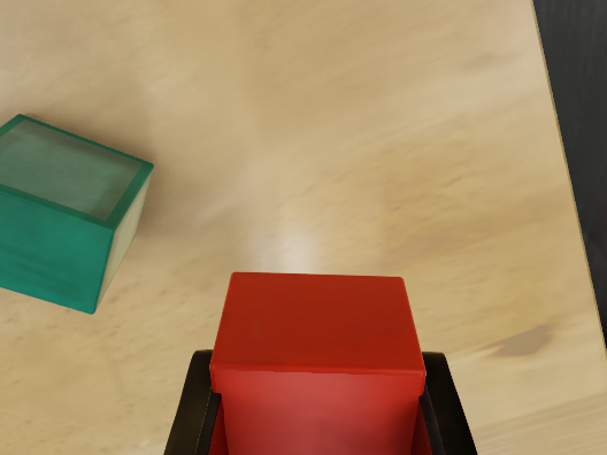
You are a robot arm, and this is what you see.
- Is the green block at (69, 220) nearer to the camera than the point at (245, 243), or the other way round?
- The green block at (69, 220).
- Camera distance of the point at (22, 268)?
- About 12.7 cm.
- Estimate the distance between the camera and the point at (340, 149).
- About 15.3 cm.
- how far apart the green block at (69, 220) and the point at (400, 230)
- About 9.4 cm.
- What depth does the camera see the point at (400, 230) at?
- About 16.6 cm.
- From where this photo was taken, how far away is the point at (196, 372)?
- About 9.8 cm.
